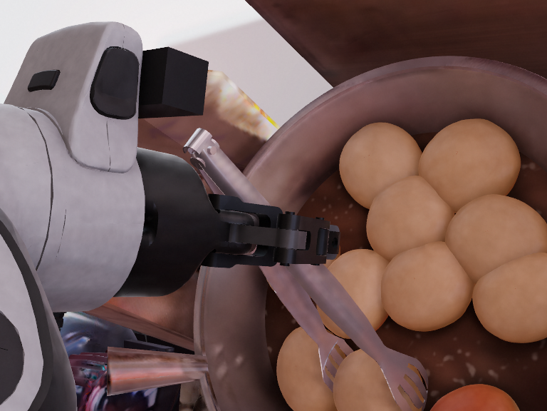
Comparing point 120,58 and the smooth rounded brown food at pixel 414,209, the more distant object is the smooth rounded brown food at pixel 414,209.
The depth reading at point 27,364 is 18.0 centimeters.
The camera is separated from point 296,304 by 48.2 centimeters.
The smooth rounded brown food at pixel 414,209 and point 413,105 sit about 10.5 centimeters from each other.
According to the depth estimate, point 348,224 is 61.1 centimeters from the camera.
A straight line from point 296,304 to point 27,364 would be 31.5 centimeters long.
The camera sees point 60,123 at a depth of 26.3 centimeters.
